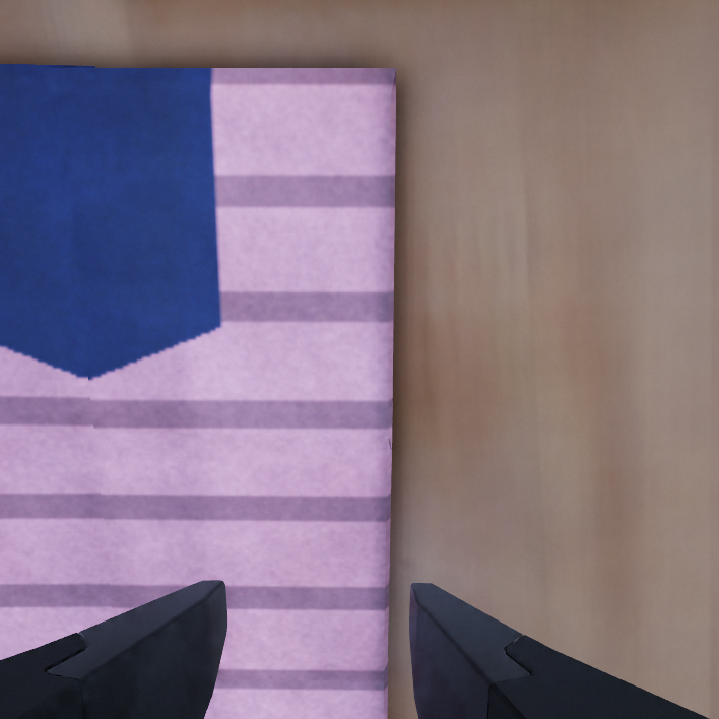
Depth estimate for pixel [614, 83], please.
Around 151 millimeters
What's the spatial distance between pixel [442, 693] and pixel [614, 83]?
Around 133 millimeters
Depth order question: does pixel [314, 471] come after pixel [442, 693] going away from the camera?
Yes
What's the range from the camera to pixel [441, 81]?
Around 151 millimeters
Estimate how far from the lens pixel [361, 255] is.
Around 151 millimeters
